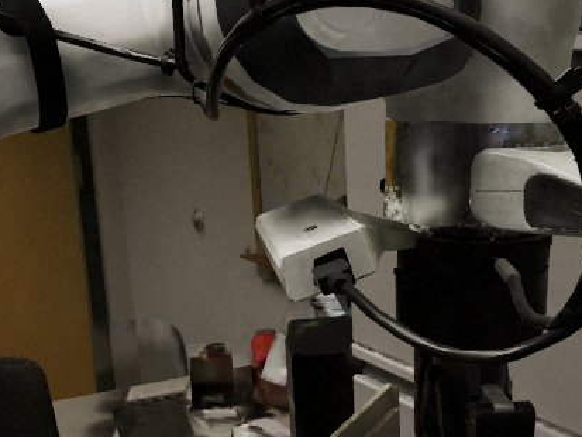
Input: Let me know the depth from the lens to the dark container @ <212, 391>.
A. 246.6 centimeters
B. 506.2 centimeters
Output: A
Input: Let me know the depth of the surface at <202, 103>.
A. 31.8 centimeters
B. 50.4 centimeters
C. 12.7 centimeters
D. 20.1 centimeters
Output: B
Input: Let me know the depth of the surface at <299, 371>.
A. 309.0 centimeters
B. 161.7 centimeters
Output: B
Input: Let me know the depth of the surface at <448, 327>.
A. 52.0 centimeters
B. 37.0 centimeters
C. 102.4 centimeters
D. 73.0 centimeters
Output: A
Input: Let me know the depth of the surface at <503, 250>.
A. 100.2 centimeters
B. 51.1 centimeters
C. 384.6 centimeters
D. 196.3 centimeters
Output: B
